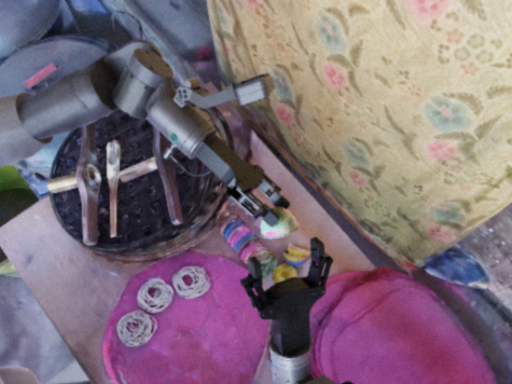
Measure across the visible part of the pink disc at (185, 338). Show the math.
True size ~ 35.2 cm
Edges: (113, 312), (261, 365)
Size in pixels = sqrt((261 - 113)**2 + (365 - 312)**2) = 157 px
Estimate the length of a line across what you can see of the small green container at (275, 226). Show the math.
True size ~ 5.3 cm
Edges: (265, 238), (290, 212)
Size in pixels = sqrt((290 - 265)**2 + (238 - 212)**2) = 36 px
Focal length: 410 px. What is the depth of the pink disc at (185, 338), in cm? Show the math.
Depth = focal length * true size / size in pixels = 410 * 35.2 / 157 = 91.9 cm
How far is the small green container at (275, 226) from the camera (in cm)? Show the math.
Depth = focal length * true size / size in pixels = 410 * 5.3 / 36 = 60.4 cm
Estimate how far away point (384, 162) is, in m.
0.80
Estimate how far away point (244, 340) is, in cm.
91.2
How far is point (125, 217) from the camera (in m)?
0.91
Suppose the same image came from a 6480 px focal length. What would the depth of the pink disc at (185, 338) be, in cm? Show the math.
Depth = focal length * true size / size in pixels = 6480 * 35.2 / 157 = 1452.8 cm
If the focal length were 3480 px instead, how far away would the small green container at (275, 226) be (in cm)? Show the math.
Depth = focal length * true size / size in pixels = 3480 * 5.3 / 36 = 512.3 cm
